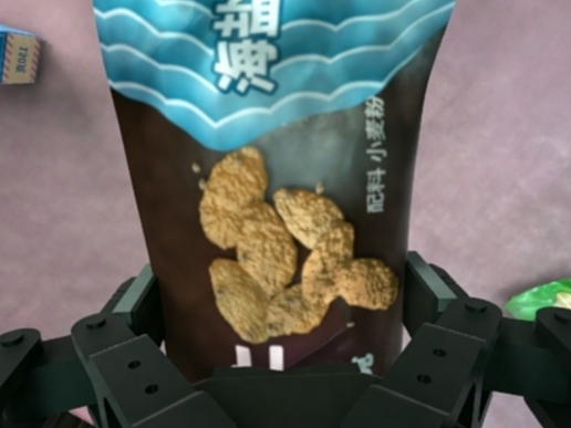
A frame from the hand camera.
What is the range offset of point column 18, row 65 behind point column 164, row 241? Measure in cm. Return JSON.
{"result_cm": 23.6}
Who's farther from the camera here, point column 341, row 375 or point column 182, row 335? Return JSON.
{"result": "point column 182, row 335"}
Point column 177, row 405 is how far from the camera? Measure in cm. Return JSON.
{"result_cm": 6.7}
Out of point column 229, row 251 and point column 45, row 86, which is closer in? Return JSON.
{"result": "point column 229, row 251"}
Please estimate how far point column 341, row 375 lies from point column 182, row 335. Measure in cm. Return JSON.
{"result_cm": 6.9}
